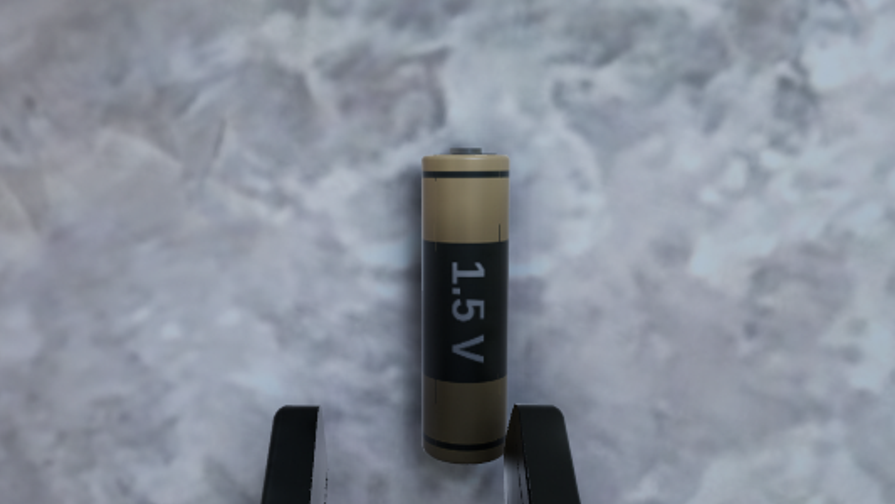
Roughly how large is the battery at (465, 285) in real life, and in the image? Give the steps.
Actual size ≈ 5.0 cm
Endpoints: (465, 147), (465, 465)
Size in pixels = 465 - 147 = 318 px
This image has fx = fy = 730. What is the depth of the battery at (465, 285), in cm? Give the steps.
Depth = focal length × actual size / size in pixels = 730 × 5.0 / 318 = 11.5 cm
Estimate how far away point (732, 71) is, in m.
0.124
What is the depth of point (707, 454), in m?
0.131
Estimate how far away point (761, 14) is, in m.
0.123
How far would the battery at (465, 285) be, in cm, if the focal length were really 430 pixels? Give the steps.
Depth = focal length × actual size / size in pixels = 430 × 5.0 / 318 = 6.8 cm
